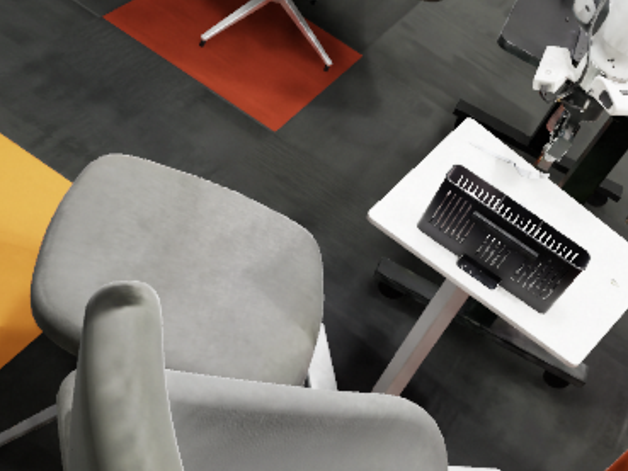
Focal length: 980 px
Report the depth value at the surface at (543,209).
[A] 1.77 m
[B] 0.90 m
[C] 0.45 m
[A]
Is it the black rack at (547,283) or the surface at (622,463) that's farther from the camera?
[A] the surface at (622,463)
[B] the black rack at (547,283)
[B]
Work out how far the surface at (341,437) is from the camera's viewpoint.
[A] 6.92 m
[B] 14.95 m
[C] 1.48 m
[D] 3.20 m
[C]
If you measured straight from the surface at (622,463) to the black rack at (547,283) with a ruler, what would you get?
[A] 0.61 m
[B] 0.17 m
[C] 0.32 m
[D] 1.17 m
[C]
